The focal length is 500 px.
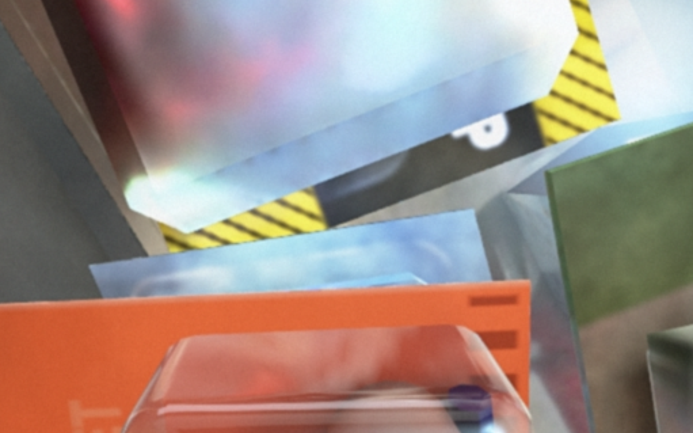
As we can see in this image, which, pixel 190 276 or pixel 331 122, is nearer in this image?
pixel 331 122

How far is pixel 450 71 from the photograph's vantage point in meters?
0.08

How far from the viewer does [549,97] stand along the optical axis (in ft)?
0.42

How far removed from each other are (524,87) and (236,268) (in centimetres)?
7.7

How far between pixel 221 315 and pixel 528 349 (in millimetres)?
61

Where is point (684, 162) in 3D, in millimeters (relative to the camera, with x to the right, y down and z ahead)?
(82, -13, 130)

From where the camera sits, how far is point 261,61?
81 millimetres

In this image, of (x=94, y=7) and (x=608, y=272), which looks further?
(x=608, y=272)

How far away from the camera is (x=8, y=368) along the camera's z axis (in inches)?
3.74

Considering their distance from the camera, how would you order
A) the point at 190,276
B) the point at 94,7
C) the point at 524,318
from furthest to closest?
the point at 190,276, the point at 524,318, the point at 94,7

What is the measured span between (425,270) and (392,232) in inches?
0.51

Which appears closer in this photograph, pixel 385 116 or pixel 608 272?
pixel 385 116

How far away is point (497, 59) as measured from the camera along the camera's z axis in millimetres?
83

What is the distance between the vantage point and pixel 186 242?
0.13 meters

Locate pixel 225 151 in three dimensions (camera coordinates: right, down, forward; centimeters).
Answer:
(-2.0, -1.1, 8.2)

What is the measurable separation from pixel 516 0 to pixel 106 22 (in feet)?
0.21

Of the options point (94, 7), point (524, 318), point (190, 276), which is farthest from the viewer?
point (190, 276)

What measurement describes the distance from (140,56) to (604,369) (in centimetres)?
13.1

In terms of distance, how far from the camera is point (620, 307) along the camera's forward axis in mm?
132

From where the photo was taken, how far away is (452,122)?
0.09m

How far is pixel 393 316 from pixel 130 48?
0.219 feet

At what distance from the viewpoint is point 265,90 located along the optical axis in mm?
81

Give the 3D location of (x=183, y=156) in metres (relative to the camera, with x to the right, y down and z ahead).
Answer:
(-0.027, -0.010, 0.081)
